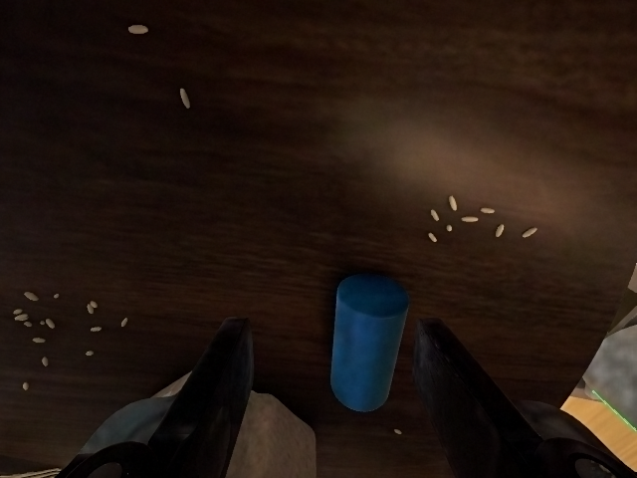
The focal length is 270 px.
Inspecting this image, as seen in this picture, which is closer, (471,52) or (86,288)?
(471,52)

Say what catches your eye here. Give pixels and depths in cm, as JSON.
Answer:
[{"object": "blue cylinder", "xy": [374, 326], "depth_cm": 10.4}]

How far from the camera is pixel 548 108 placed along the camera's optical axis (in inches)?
3.87

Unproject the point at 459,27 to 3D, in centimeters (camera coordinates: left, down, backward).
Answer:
(-4.6, -6.9, -8.8)

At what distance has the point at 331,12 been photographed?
86 mm

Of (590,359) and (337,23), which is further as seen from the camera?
(590,359)

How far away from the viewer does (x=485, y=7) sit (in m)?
0.085

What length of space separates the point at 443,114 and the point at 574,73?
0.045 m

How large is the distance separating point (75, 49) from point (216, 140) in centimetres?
5.1

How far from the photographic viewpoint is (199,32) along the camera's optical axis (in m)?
0.088

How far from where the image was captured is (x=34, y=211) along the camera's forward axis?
115mm

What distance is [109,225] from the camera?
0.118 m

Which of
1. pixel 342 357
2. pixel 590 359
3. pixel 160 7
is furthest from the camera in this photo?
pixel 590 359

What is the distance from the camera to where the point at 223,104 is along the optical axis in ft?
0.319

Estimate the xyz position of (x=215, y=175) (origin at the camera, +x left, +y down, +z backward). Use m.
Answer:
(0.041, -0.025, -0.109)

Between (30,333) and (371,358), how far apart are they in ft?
0.594

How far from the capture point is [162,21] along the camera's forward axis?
0.284 feet
